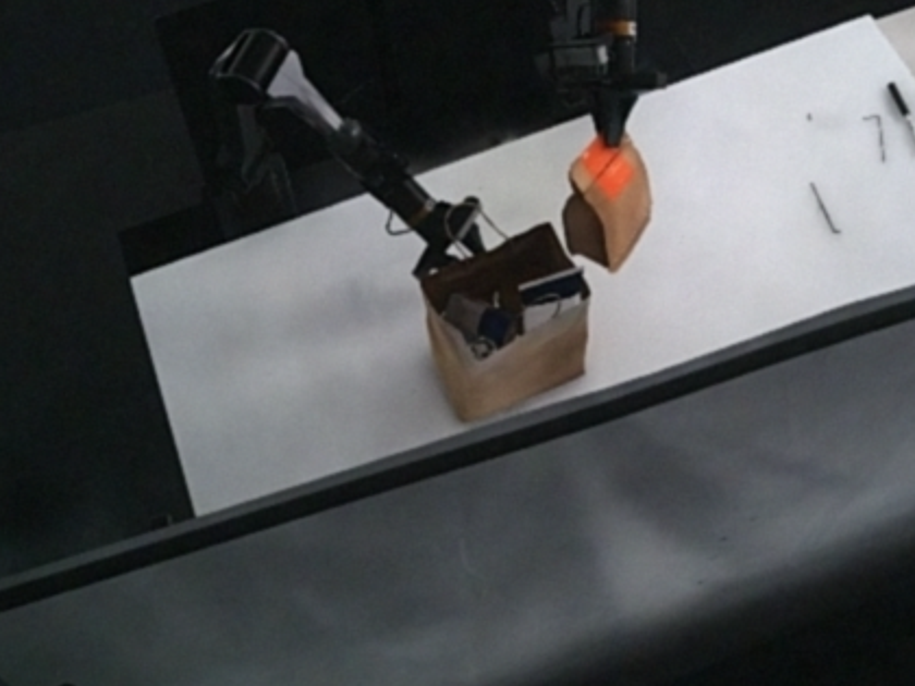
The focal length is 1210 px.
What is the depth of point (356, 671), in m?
1.371
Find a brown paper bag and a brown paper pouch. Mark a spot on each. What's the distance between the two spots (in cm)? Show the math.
Brown paper bag: at (519, 371), depth ≈ 171.6 cm
Brown paper pouch: at (615, 216), depth ≈ 154.4 cm
Difference in the image plane ≈ 25.1 cm
Depth difference = 171.6 − 154.4 = 17.2 cm
Straight-line distance = √(difference in the image plane² + depth difference²) = √(25.1² + 17.2²) = 30.4 cm
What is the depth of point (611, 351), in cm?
189.3
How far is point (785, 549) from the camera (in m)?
1.595
